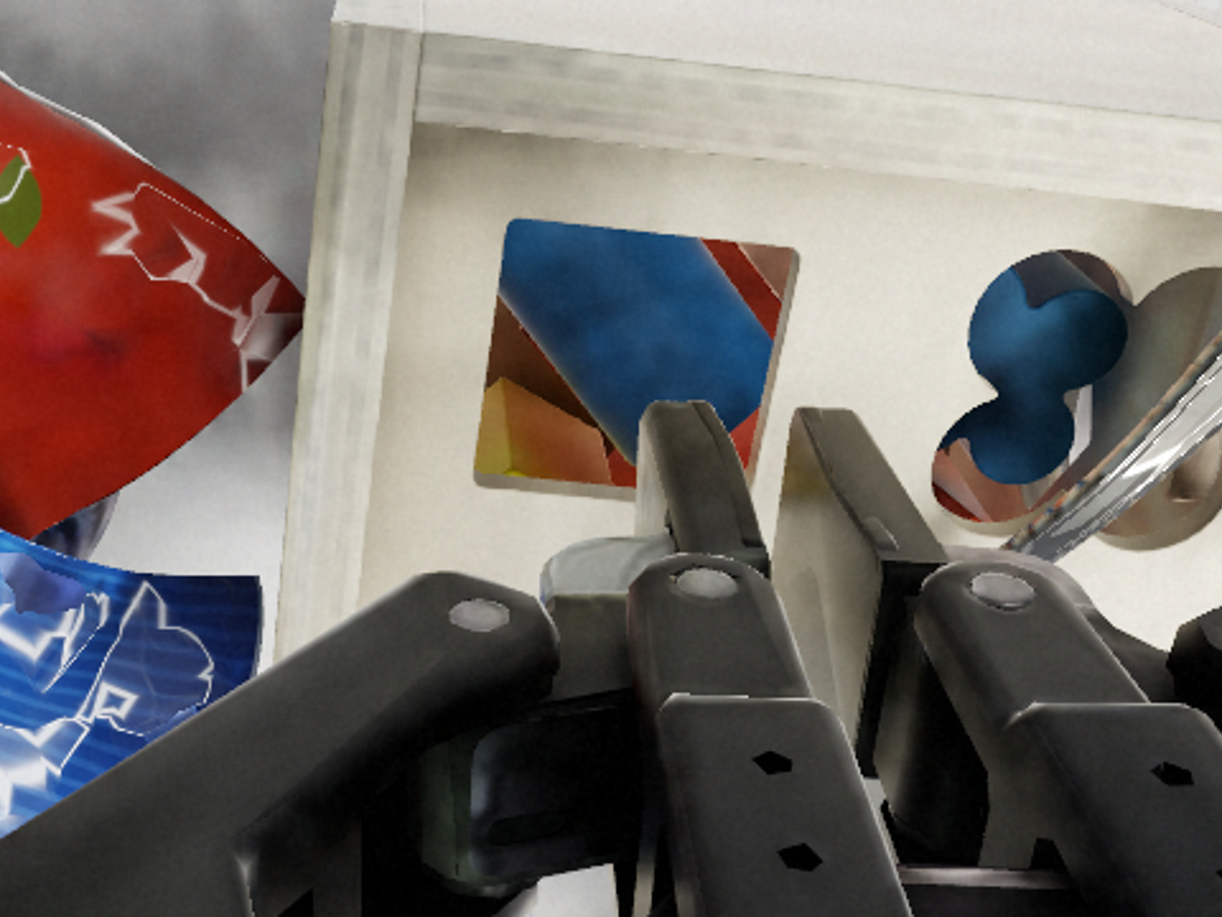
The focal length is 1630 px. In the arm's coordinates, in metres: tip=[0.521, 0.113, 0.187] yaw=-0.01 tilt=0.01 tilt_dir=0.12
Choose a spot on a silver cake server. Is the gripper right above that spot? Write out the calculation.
Silver cake server: pixel (1195, 398)
Going straight down, the gripper lands at: (640, 229)
Gap right in the image ≈ 0.051 m
Gap up in the image ≈ 0.008 m, ignoring height (the point only appears below the landing spot because of the viewpoint)
Image right, in the arm's axes = (cos(yaw), sin(yaw)) = (cos(-0.01), sin(-0.01)) = (1.000, -0.010)
Image up, in the arm's axes = (-sin(yaw), cos(yaw)) = (0.010, 1.000)
Move = gap right × image right + gap up × image up = 0.051 × (1.000, -0.010) + 0.008 × (0.010, 1.000) = (0.051, 0.007) m
Target = tip + move = (0.521, 0.113) + (0.051, 0.007) = (0.572, 0.120) m
Length of the move = √(0.051² + 0.007²) = 0.051 m
Lined up (within 0.02 m)? 0.051 ≥ 0.02, so no
